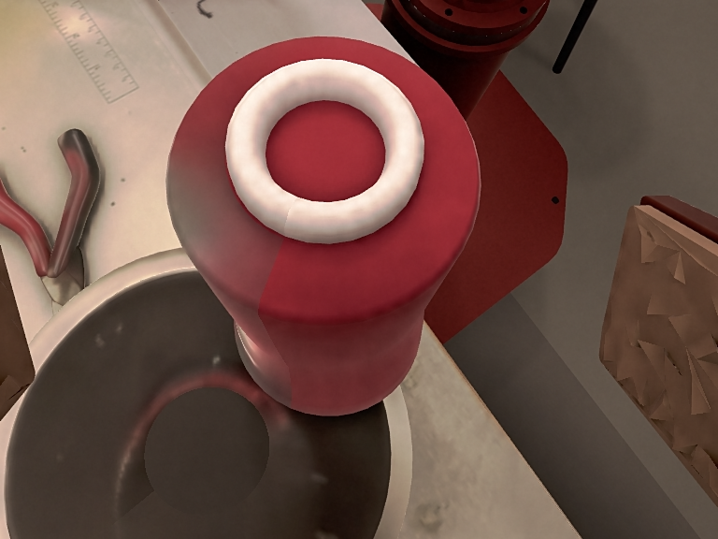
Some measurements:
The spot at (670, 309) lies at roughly 5.9 cm from the camera.
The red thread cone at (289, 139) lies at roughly 6.7 cm from the camera.
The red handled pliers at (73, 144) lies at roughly 30.7 cm from the camera.
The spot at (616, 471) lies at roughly 110.3 cm from the camera.
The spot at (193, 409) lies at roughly 16.5 cm from the camera.
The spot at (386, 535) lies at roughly 16.4 cm from the camera.
